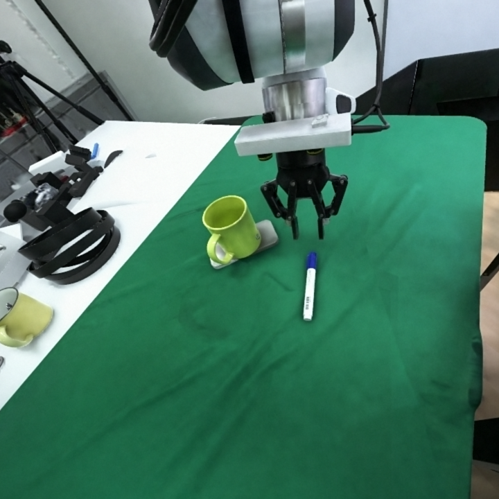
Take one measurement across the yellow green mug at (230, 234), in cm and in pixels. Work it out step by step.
Actual span ≈ 12.3 cm
Endpoints: (218, 199), (239, 258)
Span in the image = √((239 − 218)² + (258 − 199)²) = 63 px
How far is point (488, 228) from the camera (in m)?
1.269
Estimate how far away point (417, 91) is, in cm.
126.7
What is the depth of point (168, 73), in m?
1.552
